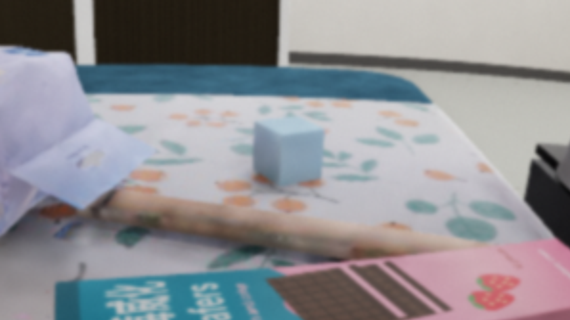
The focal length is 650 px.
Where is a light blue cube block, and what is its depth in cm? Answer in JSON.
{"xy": [293, 160], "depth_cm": 41.9}
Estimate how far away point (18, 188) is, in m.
0.349
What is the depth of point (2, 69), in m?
0.348
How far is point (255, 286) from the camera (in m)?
0.225
